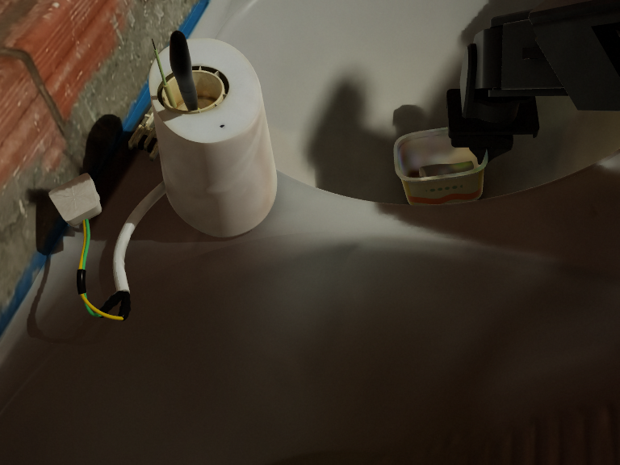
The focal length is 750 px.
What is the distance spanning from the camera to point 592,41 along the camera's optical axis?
1.767 feet

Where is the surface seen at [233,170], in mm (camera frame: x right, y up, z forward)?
(-62, 50, 608)

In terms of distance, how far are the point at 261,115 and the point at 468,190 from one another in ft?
1.353

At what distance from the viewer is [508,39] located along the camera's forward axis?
0.695 m

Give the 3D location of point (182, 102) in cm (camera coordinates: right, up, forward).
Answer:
(-11.1, 11.3, 65.0)

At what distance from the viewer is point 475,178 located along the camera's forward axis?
36.40 inches

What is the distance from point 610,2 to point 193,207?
36.2 centimetres

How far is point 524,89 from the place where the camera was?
0.687 meters

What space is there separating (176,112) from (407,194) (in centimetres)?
42.8

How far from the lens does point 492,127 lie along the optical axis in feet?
2.802

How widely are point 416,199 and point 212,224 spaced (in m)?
0.381

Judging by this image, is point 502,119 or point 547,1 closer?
point 547,1

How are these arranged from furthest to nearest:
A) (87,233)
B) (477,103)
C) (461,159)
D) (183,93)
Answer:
(461,159), (477,103), (87,233), (183,93)

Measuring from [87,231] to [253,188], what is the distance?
0.460ft

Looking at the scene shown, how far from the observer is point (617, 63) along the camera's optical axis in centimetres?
53.9

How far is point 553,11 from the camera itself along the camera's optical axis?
1.838ft

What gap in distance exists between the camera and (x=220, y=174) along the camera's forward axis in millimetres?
607

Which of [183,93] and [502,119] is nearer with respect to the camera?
[183,93]

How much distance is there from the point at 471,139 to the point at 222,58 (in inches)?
13.80

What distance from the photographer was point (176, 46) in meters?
0.494

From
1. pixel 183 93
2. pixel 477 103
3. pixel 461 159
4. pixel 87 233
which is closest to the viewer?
pixel 183 93

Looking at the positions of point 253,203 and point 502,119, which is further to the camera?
point 502,119

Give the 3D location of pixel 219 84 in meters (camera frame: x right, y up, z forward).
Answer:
(-0.076, 0.125, 0.627)
